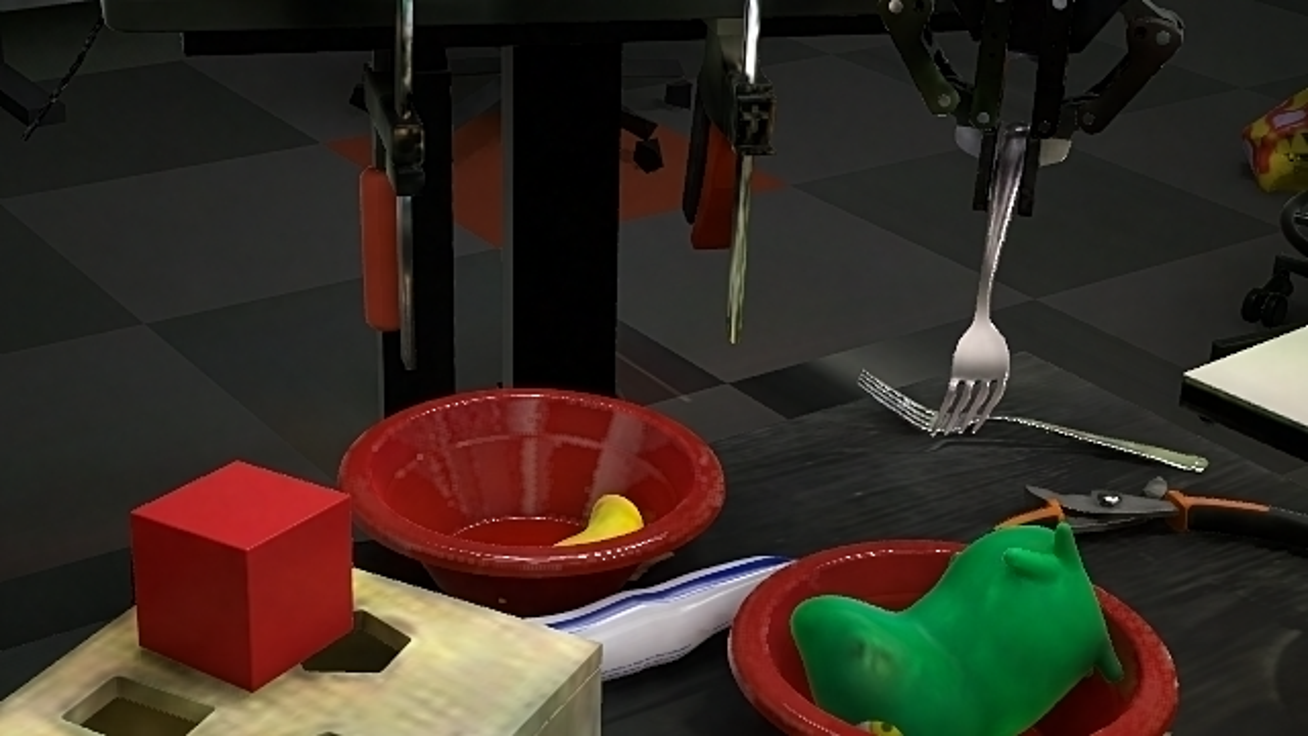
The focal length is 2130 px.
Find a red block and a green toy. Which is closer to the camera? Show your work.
Red block: pixel (281, 569), depth ≈ 63.2 cm
Green toy: pixel (937, 673), depth ≈ 81.6 cm
Depths: 63.2 < 81.6
Answer: red block
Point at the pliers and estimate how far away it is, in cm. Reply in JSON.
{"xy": [1221, 514], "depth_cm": 104.1}
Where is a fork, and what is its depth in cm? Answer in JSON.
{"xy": [977, 362], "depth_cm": 90.1}
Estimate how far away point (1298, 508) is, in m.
1.077
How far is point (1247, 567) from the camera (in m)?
1.019
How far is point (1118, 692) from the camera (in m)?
0.847
